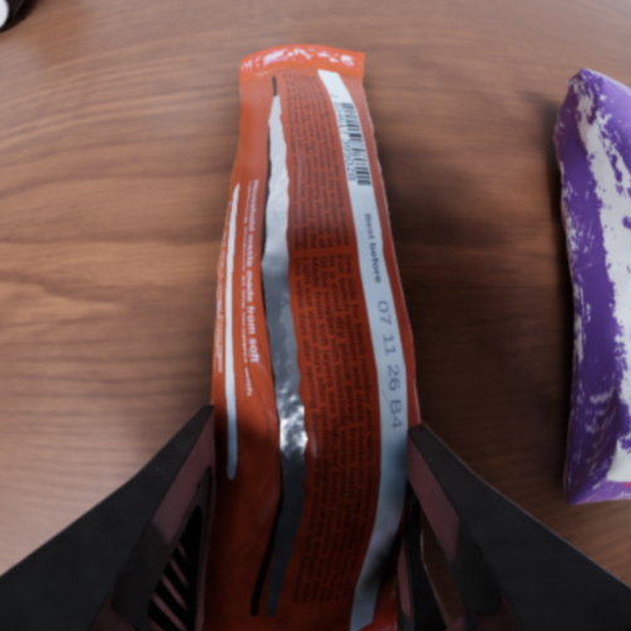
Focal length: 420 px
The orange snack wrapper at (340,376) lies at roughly 3.3 inches from the camera.
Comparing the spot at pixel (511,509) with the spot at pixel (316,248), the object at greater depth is the spot at pixel (316,248).
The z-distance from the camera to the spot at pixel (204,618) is 2.9 inches.
